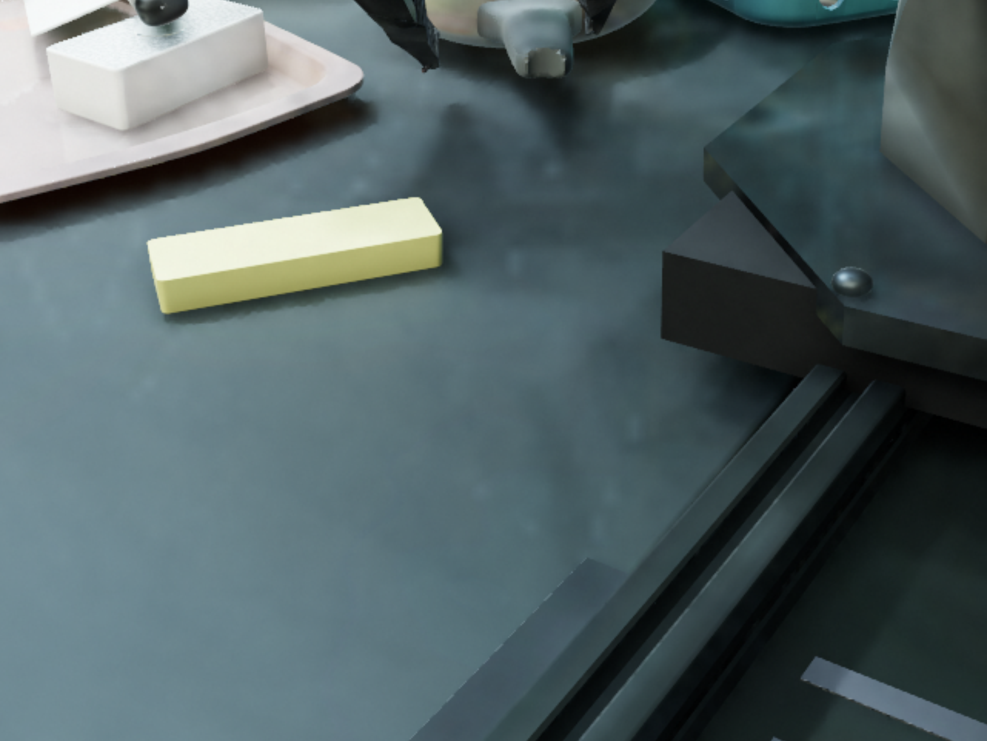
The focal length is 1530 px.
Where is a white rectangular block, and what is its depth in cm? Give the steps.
Position in the image: (151, 62)
Edge pixels: (55, 99), (264, 27)
Apparent size = √((264 − 55)² + (99 − 27)²) = 221 px
Actual size ≈ 7.6 cm
Distance from the camera = focal length × actual size / apparent size = 1530 × 7.6 / 221 = 52.6 cm
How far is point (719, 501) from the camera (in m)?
0.285
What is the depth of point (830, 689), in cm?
26.8
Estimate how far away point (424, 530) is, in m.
0.311
